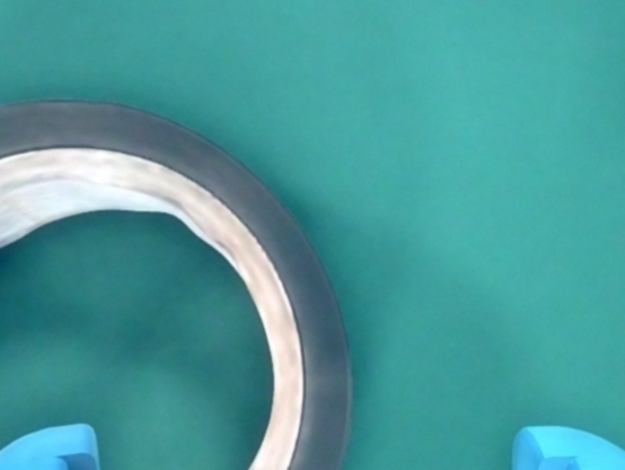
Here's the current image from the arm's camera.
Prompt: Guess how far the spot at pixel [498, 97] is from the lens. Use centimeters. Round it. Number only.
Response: 12

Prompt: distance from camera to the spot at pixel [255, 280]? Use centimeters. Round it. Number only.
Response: 10

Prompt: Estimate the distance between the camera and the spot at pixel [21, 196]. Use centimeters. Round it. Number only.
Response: 11

